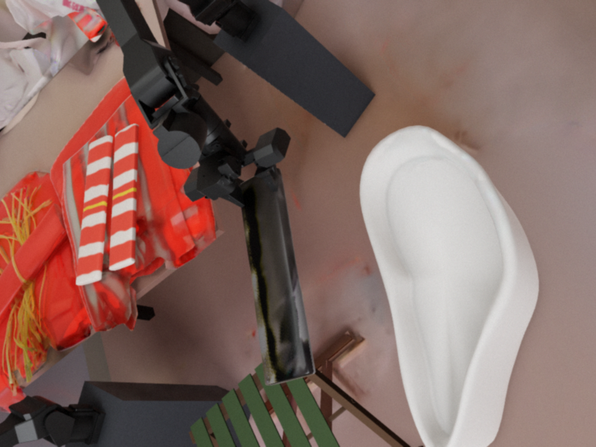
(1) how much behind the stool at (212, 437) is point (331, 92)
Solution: My estimate is 22.0 centimeters.
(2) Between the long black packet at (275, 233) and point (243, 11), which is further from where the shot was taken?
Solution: The farther one is point (243, 11).
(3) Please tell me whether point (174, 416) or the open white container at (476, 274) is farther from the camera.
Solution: Farther: point (174, 416)
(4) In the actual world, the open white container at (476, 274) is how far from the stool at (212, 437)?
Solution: I get 63.0 centimeters.
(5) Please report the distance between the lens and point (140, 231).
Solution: Close to 116.7 centimeters.
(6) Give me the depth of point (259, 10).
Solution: Looks like 121.4 centimeters.
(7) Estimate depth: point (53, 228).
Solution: Somewhere near 138.2 centimeters.
